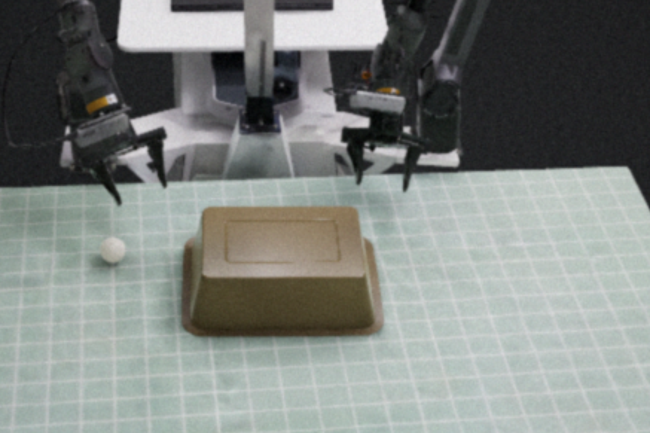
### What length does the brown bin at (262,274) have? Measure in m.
0.31 m

